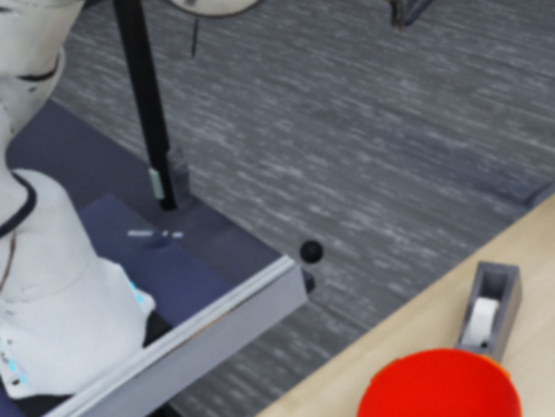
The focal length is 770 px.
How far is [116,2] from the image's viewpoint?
893 mm

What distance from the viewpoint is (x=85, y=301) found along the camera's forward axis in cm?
82.7

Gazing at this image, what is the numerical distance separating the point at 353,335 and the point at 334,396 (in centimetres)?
135.0

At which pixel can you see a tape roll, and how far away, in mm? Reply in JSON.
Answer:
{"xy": [481, 323], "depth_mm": 707}

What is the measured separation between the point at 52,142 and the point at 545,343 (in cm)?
92.5

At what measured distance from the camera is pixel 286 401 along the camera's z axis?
0.755m

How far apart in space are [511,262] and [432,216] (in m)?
1.576

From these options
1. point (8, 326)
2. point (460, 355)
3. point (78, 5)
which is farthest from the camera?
point (8, 326)

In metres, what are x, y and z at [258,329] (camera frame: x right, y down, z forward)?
(-0.022, 0.148, 0.943)

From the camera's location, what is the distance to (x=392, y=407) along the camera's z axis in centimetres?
68.4

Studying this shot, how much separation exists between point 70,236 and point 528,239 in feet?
1.625

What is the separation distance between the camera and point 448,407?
693mm

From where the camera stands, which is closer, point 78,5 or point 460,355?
point 78,5

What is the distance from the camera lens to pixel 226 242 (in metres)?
1.091

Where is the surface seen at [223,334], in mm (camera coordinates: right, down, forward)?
(-61, 147, 908)

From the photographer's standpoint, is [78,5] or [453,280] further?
[453,280]

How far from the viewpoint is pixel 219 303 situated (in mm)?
914

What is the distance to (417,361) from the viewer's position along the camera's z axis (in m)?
0.673
